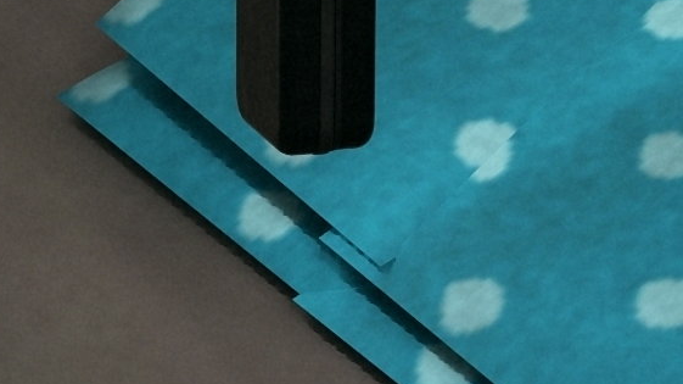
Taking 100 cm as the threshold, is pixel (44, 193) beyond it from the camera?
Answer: No
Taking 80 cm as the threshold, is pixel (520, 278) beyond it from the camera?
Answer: No
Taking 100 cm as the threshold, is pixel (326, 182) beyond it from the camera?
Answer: No
